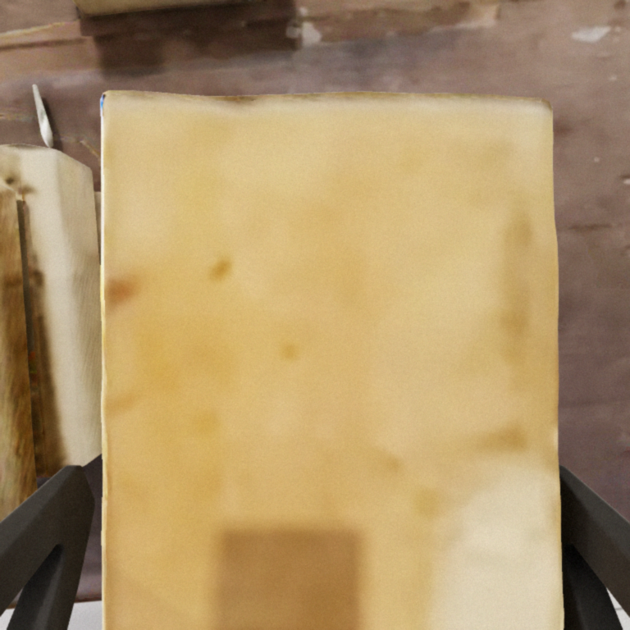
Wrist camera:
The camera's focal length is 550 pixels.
the thin off-white stick side relative to gripper (left/right):
left
tool tip to the thin off-white stick along axis:
8 in
finger-to-point at x=505, y=111 gap:
3 in
measured fingertip distance to the point at x=261, y=290:
2 in
required lateral move for the point at x=89, y=308:
left
